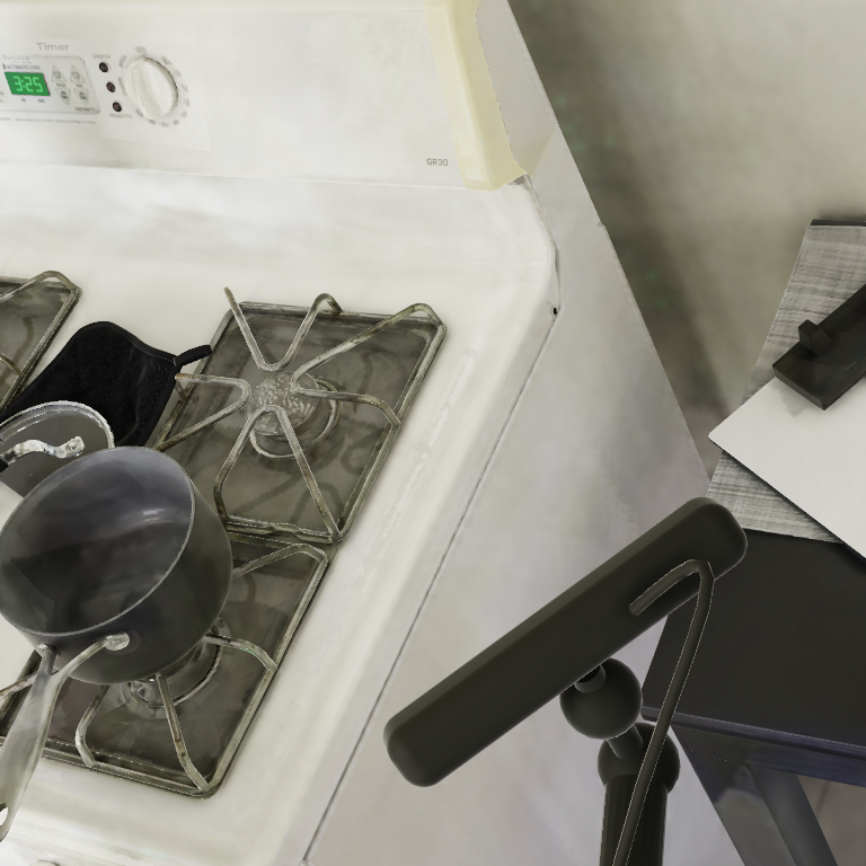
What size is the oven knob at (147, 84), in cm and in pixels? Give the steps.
Real size ≈ 5.0 cm
Edge pixels: (129, 63), (171, 110)
Size in pixels = √((171 − 129)² + (110 − 63)²) = 63 px
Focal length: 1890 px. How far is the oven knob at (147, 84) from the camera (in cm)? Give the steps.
Depth = focal length × real size / size in pixels = 1890 × 5.0 / 63 = 150.0 cm
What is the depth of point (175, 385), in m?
1.579
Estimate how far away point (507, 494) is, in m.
1.506
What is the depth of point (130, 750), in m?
1.416
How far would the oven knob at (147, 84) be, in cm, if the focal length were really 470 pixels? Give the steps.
Depth = focal length × real size / size in pixels = 470 × 5.0 / 63 = 37.3 cm
